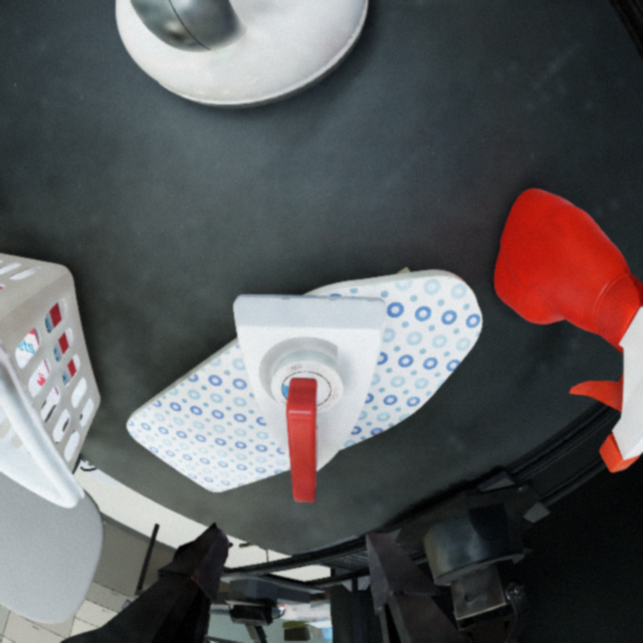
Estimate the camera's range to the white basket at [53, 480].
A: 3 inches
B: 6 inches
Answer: B
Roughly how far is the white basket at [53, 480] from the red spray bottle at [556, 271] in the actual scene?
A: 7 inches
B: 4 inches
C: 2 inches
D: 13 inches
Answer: D
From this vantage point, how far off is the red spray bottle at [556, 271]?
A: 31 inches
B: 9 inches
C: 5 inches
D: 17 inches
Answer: C
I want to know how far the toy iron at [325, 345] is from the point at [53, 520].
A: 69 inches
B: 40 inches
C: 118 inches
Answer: B
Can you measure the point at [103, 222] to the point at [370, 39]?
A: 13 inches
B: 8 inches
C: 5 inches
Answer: B
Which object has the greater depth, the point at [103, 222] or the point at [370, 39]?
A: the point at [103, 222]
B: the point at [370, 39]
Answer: A
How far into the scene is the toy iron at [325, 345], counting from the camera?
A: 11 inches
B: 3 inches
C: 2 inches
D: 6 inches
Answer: D
